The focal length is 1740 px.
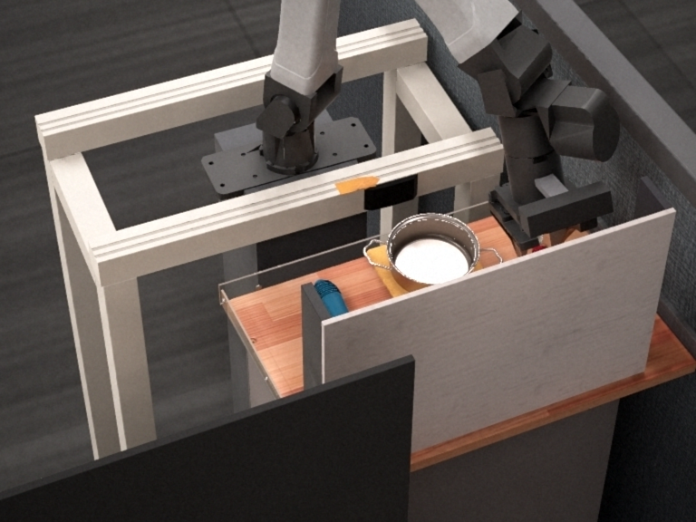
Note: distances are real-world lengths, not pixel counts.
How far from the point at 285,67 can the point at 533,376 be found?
1.469 ft

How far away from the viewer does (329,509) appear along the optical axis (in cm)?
150.1

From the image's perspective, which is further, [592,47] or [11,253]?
[11,253]

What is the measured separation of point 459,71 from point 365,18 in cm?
28.7

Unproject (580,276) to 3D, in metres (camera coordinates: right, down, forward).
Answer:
(0.221, 0.015, 1.653)

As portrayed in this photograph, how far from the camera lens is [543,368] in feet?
5.684

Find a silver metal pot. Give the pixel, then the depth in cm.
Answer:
[458, 248], 192.0 cm

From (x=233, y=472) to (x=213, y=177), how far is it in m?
0.673

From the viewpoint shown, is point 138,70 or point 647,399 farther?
point 138,70

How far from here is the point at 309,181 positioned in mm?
2016

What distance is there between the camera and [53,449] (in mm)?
2681

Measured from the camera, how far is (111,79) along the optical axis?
3.286 meters

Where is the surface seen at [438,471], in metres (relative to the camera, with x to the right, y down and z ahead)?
(0.093, 0.217, 1.795)

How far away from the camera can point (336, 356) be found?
1.582 m

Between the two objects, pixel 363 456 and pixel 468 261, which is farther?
pixel 468 261

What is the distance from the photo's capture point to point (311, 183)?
201.4cm

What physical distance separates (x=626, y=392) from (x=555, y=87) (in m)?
0.326

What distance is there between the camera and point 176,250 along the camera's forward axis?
1.961 meters
